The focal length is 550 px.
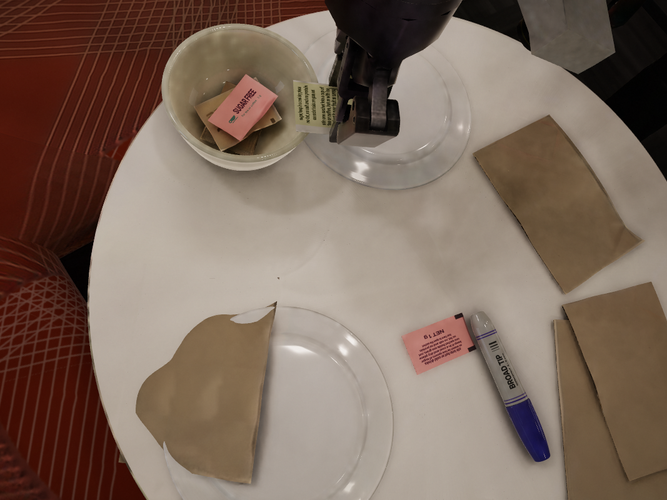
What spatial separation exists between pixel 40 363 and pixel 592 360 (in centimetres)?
61.9

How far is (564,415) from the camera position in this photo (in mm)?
495

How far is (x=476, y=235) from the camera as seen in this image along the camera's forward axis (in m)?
0.53

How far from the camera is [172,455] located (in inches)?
16.61

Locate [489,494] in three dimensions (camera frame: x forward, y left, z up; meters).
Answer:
(0.465, -0.133, -0.208)

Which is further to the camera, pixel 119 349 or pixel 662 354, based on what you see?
pixel 662 354

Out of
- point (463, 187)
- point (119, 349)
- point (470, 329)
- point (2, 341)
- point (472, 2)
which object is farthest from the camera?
point (472, 2)

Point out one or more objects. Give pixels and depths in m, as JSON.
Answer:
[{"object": "pink sweetener packet", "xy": [455, 332], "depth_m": 0.498}, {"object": "marker", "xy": [499, 369], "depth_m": 0.482}, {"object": "overlapping brown napkins", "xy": [647, 381], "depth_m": 0.520}, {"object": "brown flat sheet", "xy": [215, 370], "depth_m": 0.438}]

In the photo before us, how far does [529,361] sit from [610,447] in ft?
0.34

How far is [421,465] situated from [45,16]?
0.80 meters

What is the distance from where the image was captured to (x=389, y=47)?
0.974 ft

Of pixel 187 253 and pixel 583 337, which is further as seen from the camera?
pixel 583 337

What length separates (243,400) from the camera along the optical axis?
1.399 ft

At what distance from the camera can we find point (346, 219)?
51.0cm

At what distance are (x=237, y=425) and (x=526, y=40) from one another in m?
0.33

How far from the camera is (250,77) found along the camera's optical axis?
19.56 inches

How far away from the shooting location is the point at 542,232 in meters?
0.55

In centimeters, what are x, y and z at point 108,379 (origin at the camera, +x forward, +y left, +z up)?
(43.1, 17.8, -10.3)
